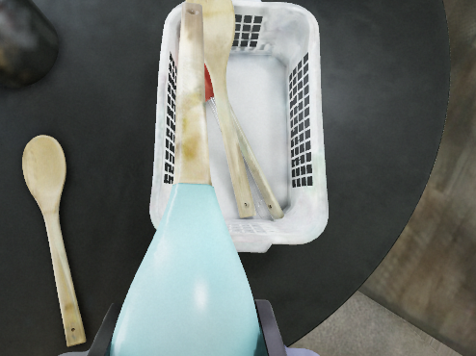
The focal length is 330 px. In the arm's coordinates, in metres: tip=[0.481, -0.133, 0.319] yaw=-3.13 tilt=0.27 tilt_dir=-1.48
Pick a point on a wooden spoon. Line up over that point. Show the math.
Wooden spoon: at (48, 165)
Spot straight below the gripper: (205, 238)
Gap right in the image ≈ -0.232 m
Gap up in the image ≈ 0.104 m
Image right, in the arm's axes = (cos(yaw), sin(yaw)) = (cos(-3.13), sin(-3.13)) = (-1.000, -0.012)
Image up, in the arm's axes = (-sin(yaw), cos(yaw)) = (0.012, -1.000)
Move = gap right × image right + gap up × image up = -0.232 × (-1.000, -0.012) + 0.104 × (0.012, -1.000) = (0.233, -0.101) m
New position = tip + move = (0.481, -0.133) + (0.233, -0.101) = (0.714, -0.234) m
Distance to move = √(0.233² + (-0.101)²) = 0.254 m
Already lined up (within 0.02 m)? 0.254 ≥ 0.02, so no
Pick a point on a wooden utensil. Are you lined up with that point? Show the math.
Wooden utensil: at (213, 11)
Spot straight below the gripper: (205, 238)
Gap right in the image ≈ 0.011 m
Gap up in the image ≈ 0.284 m
Image right, in the arm's axes = (cos(yaw), sin(yaw)) = (cos(-3.13), sin(-3.13)) = (-1.000, -0.012)
Image up, in the arm's axes = (-sin(yaw), cos(yaw)) = (0.012, -1.000)
Move = gap right × image right + gap up × image up = 0.011 × (-1.000, -0.012) + 0.284 × (0.012, -1.000) = (-0.008, -0.284) m
New position = tip + move = (0.481, -0.133) + (-0.008, -0.284) = (0.473, -0.417) m
Distance to move = √((-0.008)² + (-0.284)²) = 0.284 m
Lined up (within 0.02 m)? 0.284 ≥ 0.02, so no
